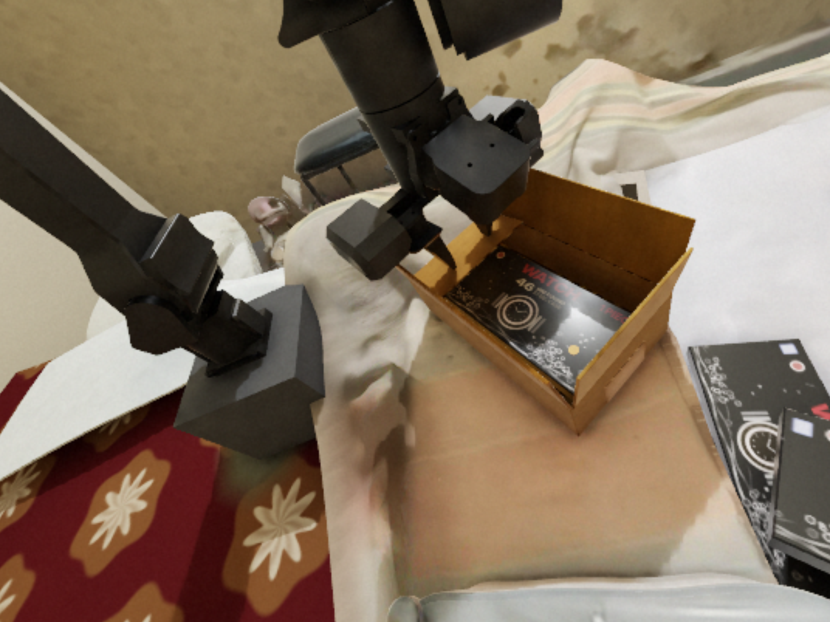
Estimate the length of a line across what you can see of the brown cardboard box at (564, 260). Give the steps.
Actual size ≈ 15.9 cm
Endpoints: (484, 355), (620, 195)
Size in the image = √((620 - 484)² + (355 - 195)²) = 210 px
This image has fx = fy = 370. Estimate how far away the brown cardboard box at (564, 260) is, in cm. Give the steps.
Distance from the camera = focal length × actual size / size in the image = 370 × 15.9 / 210 = 28.0 cm
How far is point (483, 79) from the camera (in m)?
1.39
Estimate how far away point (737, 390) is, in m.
0.31
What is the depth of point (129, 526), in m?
0.46
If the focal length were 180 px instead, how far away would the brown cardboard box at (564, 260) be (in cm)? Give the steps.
Distance from the camera = focal length × actual size / size in the image = 180 × 15.9 / 210 = 13.6 cm
